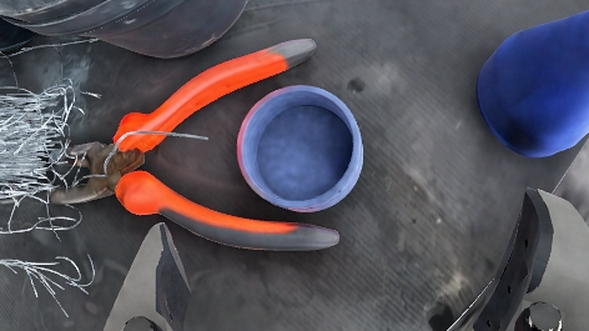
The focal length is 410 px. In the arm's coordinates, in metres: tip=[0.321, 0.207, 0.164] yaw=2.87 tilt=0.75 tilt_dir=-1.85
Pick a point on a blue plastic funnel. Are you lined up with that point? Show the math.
Blue plastic funnel: at (575, 71)
Where the gripper would land if lowered straight down: (343, 215)
Gap right in the image ≈ 0.105 m
Gap up in the image ≈ 0.057 m
Image right, in the arm's axes = (cos(yaw), sin(yaw)) = (cos(2.87), sin(2.87)) = (-0.963, 0.268)
Image up, in the arm's axes = (-sin(yaw), cos(yaw)) = (-0.268, -0.963)
Move = gap right × image right + gap up × image up = 0.105 × (-0.963, 0.268) + 0.057 × (-0.268, -0.963) = (-0.116, -0.027) m
Target = tip + move = (0.321, 0.207) + (-0.116, -0.027) = (0.205, 0.180) m
Distance to move = √((-0.116)² + (-0.027)²) = 0.119 m
Lined up (within 0.02 m)? 0.119 ≥ 0.02, so no
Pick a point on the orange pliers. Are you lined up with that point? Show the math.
Orange pliers: at (130, 151)
Where the gripper would land if lowered straight down: (343, 215)
Gap right in the image ≈ -0.124 m
Gap up in the image ≈ 0.040 m
Image right, in the arm's axes = (cos(yaw), sin(yaw)) = (cos(2.87), sin(2.87)) = (-0.963, 0.268)
Image up, in the arm's axes = (-sin(yaw), cos(yaw)) = (-0.268, -0.963)
Move = gap right × image right + gap up × image up = -0.124 × (-0.963, 0.268) + 0.040 × (-0.268, -0.963) = (0.109, -0.072) m
Target = tip + move = (0.321, 0.207) + (0.109, -0.072) = (0.430, 0.135) m
Distance to move = √(0.109² + (-0.072)²) = 0.131 m
Lined up (within 0.02 m)? 0.131 ≥ 0.02, so no
